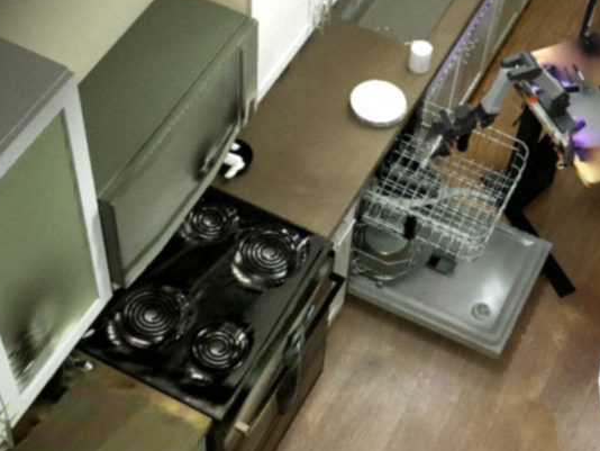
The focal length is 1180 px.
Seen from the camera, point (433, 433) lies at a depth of 4.59 metres.
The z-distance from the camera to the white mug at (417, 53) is 4.38 metres.
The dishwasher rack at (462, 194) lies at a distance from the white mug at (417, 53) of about 0.57 metres.
